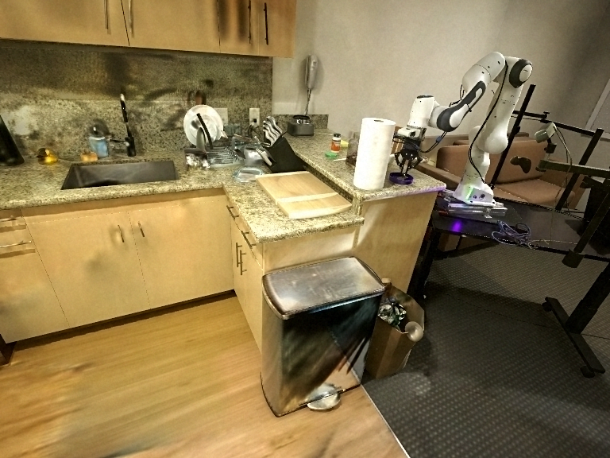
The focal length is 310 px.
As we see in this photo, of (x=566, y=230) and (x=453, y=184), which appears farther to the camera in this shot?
(x=453, y=184)

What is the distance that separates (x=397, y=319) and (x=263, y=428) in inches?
32.53

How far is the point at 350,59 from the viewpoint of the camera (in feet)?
7.389

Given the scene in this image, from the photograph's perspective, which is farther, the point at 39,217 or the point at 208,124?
the point at 208,124

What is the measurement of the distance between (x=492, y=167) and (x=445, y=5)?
142.1 centimetres

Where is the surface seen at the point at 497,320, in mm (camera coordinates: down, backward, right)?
(618, -2099, 1298)

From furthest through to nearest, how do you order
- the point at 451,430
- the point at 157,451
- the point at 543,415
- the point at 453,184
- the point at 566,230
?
1. the point at 453,184
2. the point at 566,230
3. the point at 543,415
4. the point at 451,430
5. the point at 157,451

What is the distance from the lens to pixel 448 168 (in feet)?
8.774

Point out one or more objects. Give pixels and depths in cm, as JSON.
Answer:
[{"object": "wooden cutting board", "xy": [304, 199], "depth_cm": 143.8}, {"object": "white paper towel roll", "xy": [372, 151], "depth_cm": 128.2}, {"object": "dark grey appliance", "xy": [303, 130], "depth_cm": 207.5}, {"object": "pedal bin", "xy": [328, 333], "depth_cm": 128.3}, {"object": "knife block", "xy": [280, 158], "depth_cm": 168.9}]

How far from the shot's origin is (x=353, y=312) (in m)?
1.279

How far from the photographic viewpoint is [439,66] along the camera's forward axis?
103.13 inches

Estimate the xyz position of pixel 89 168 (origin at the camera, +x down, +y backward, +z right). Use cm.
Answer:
(-33.4, -173.7, -120.2)

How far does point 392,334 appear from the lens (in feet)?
4.877

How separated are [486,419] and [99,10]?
255.3 centimetres

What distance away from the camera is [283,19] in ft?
5.418

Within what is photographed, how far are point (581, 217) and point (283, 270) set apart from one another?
69.57 inches

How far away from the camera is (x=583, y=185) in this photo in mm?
1237

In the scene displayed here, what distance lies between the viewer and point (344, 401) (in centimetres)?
153.4
